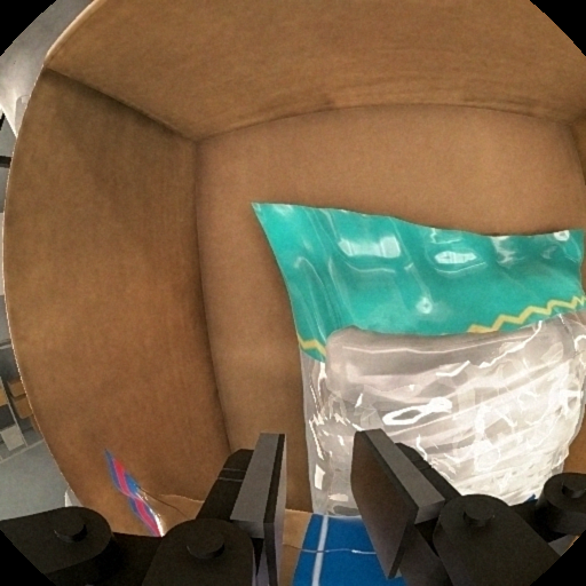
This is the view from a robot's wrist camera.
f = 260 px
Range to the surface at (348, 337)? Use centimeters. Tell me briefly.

It's roughly 8.1 cm from the lens.

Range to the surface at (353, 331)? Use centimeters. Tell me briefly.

It's roughly 8.3 cm from the lens.

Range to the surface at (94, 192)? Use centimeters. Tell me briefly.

It's roughly 7.5 cm from the lens.

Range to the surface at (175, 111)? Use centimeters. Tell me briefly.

It's roughly 9.8 cm from the lens.

